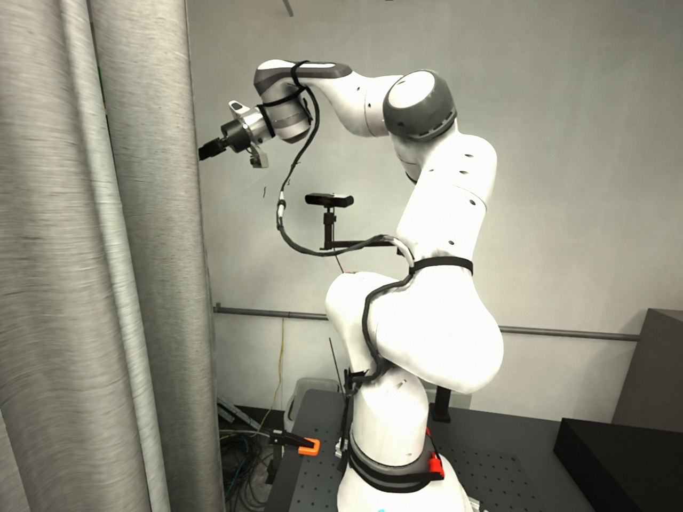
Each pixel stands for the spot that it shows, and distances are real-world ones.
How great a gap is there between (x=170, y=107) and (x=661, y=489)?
111.7cm

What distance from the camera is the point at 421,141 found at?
1.330 ft

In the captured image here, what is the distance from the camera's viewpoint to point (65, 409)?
0.416 metres

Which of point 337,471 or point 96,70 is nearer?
point 96,70

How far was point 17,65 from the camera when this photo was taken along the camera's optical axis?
12.14 inches

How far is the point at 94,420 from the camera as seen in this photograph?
424 millimetres

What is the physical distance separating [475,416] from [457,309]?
587 millimetres

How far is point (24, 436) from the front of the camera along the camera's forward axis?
1.287 ft

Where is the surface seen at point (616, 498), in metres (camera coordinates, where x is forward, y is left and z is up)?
(0.468, -0.472, -0.418)

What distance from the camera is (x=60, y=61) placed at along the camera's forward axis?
0.334 metres

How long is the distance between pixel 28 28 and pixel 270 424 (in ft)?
6.975

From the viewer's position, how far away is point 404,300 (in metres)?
0.340

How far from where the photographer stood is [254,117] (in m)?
0.715

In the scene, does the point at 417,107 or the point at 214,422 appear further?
the point at 214,422

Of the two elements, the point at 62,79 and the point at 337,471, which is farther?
the point at 337,471

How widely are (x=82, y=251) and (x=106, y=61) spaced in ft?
1.193

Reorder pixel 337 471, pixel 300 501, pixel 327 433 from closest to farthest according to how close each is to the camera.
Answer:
pixel 300 501 → pixel 337 471 → pixel 327 433

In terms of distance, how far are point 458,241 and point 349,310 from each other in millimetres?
172

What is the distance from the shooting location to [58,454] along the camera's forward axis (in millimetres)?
428

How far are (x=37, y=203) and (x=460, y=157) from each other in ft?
1.822

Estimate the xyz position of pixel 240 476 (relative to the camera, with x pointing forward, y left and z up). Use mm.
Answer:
(1556, 578, -1261)

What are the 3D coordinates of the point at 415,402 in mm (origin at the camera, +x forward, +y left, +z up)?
(379, -103, -204)

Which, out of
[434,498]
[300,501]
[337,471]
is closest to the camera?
[434,498]
